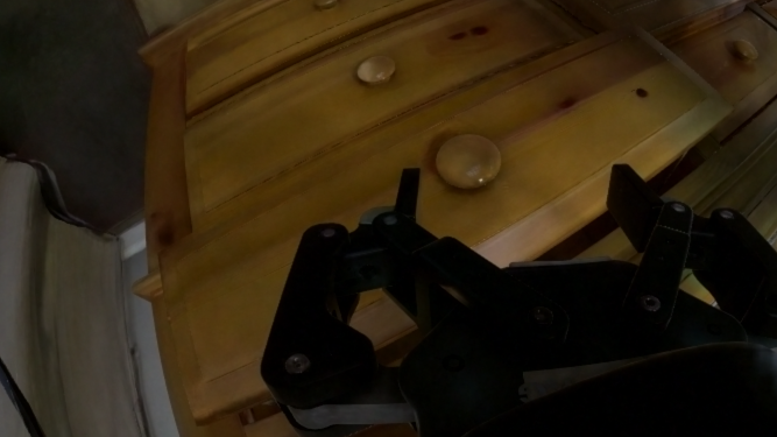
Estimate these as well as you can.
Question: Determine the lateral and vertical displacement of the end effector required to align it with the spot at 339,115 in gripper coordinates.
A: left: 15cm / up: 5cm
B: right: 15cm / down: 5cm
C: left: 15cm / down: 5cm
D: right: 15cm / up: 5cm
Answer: C

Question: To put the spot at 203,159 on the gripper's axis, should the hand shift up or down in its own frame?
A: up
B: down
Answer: B

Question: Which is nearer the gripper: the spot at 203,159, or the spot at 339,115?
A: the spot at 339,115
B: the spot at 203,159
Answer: A

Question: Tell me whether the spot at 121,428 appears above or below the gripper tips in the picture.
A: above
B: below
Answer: B

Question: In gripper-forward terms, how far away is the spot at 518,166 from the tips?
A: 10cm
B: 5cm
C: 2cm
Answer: A

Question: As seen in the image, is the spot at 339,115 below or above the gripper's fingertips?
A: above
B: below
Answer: A

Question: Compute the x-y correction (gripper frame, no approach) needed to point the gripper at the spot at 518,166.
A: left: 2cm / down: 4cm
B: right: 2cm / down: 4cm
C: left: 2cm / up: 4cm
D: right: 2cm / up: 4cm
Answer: B

